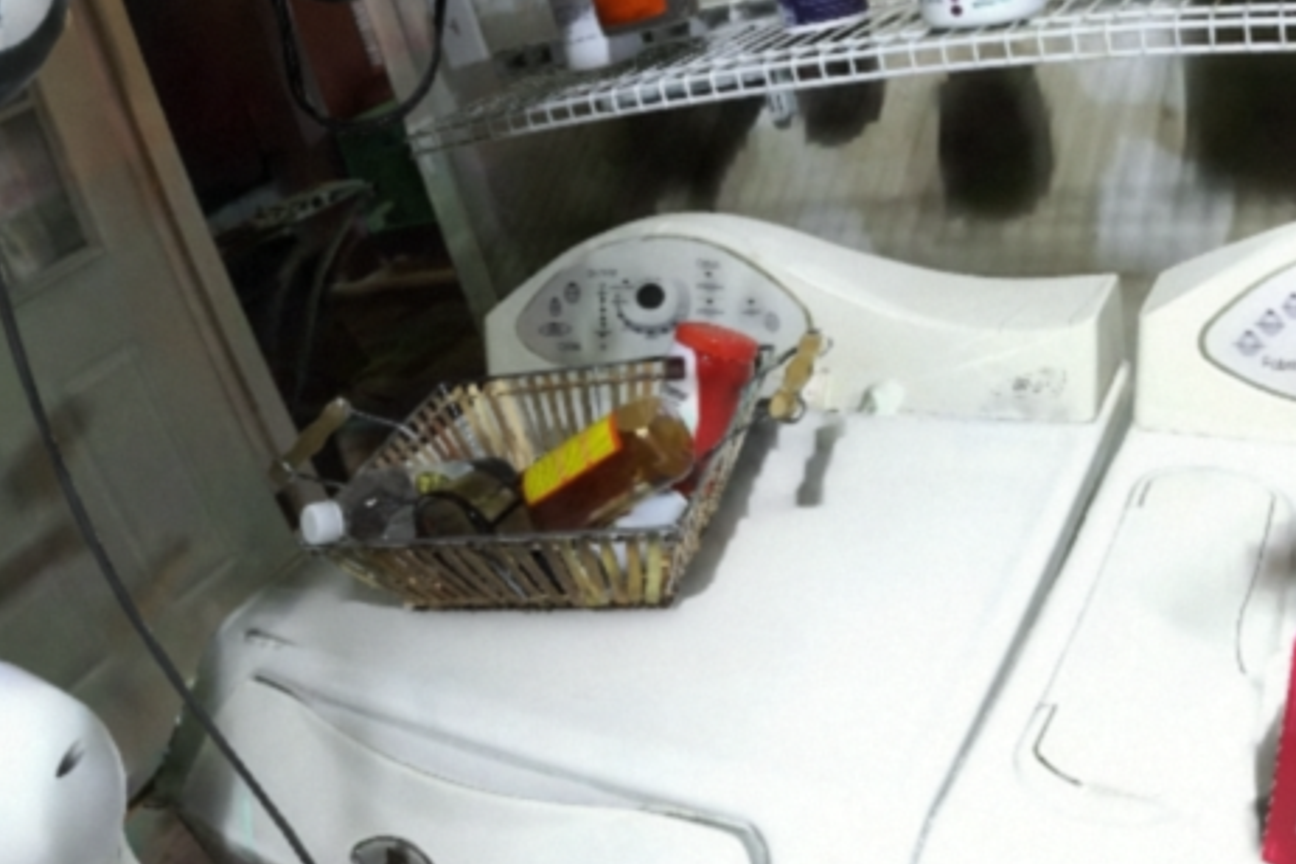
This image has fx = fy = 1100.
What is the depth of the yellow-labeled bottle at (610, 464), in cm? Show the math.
Physical size ≈ 13.3 cm
Opposite edges: (530, 511), (683, 423)
Size in pixels = √((683 − 530)² + (511 − 423)²) = 177 px
Distance = focal length × physical size ÷ size in pixels = 1100 × 13.3 ÷ 177 = 82.7 cm
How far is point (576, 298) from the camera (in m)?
1.100
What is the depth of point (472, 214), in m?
1.498
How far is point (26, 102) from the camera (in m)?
1.612
